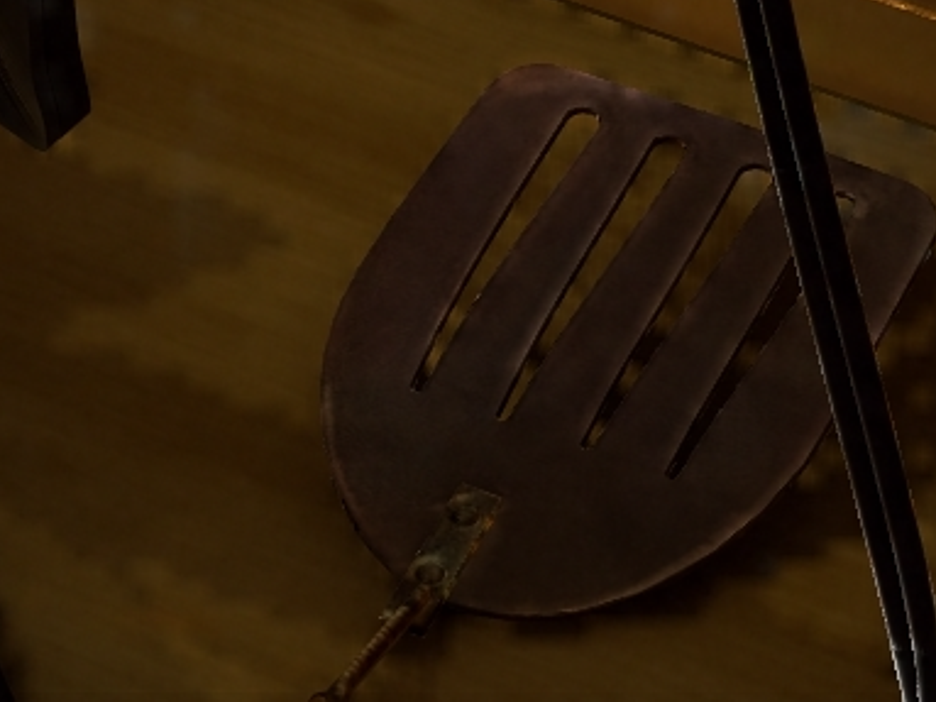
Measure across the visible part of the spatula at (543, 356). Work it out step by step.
True span: about 6.3 cm
Edges: (320, 412), (772, 300)
Apparent span = sqrt((772 - 320)^2 + (412 - 300)^2) = 466 px
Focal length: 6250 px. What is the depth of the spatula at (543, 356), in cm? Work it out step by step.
Depth = focal length * true span / apparent span = 6250 * 6.3 / 466 = 84.5 cm
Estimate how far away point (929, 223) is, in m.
0.852
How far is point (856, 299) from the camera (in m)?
0.644
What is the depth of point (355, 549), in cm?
83.1
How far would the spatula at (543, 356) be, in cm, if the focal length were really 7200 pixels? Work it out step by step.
Depth = focal length * true span / apparent span = 7200 * 6.3 / 466 = 97.3 cm
